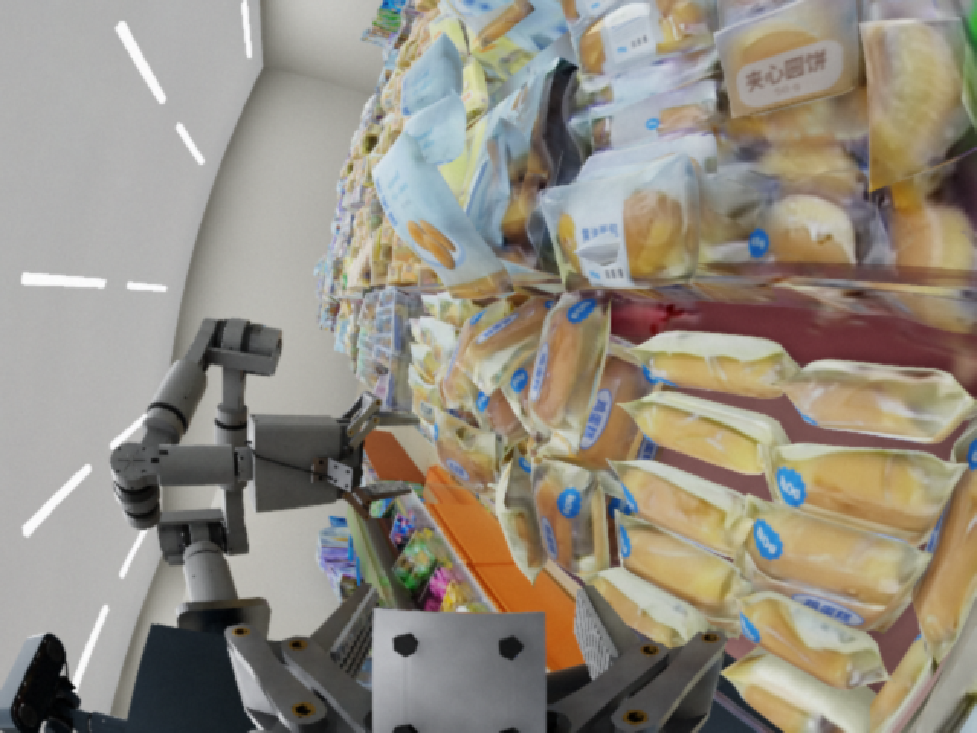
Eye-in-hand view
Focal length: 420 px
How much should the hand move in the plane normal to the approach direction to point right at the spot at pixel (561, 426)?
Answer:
The in-plane displacement from the gripper axis to the spot at pixel (561, 426) amounts to 7.1 centimetres to the right and 6.9 centimetres up.
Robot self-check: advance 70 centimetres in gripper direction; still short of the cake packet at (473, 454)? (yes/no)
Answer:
No.
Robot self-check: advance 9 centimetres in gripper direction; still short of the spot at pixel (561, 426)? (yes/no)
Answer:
Yes.
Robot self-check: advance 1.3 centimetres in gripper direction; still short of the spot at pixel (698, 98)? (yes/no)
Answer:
Yes.
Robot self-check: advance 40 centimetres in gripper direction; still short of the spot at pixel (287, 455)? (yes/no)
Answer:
No.
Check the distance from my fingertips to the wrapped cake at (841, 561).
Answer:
Close to 22.0 centimetres.
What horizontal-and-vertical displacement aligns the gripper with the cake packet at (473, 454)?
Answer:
1.3 centimetres to the left and 3.0 centimetres up, then it's aligned.
